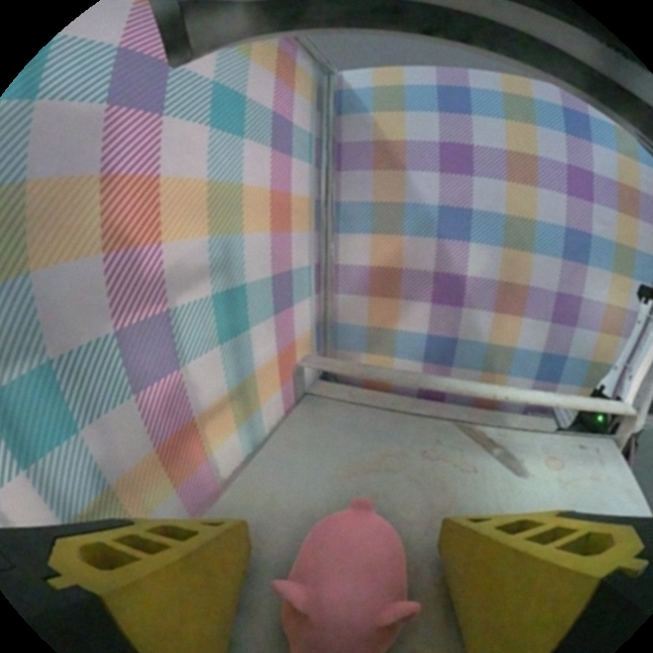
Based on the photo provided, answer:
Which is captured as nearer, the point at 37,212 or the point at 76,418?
the point at 37,212

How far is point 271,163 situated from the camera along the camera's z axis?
501mm

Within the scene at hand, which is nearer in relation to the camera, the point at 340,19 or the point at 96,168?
the point at 340,19

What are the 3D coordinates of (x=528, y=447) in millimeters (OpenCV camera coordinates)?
(102, 60, 110)

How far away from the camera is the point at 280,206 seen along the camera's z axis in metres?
0.56

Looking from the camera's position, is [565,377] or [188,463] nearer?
[188,463]

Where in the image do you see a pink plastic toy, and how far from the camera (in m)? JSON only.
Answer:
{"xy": [349, 616], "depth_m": 0.036}

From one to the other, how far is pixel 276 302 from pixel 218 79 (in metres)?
0.45

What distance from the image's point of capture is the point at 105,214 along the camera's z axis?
231 millimetres

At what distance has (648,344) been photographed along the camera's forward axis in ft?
0.76

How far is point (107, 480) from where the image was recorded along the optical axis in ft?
0.80

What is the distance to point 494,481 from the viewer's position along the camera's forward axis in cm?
9.5

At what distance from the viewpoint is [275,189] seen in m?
0.53

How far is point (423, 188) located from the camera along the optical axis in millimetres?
648

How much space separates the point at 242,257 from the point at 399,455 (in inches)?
17.31

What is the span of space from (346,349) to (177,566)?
0.84 meters

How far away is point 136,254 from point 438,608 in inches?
15.17

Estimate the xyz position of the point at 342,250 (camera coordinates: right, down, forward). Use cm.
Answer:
(4.3, -21.3, 78.2)
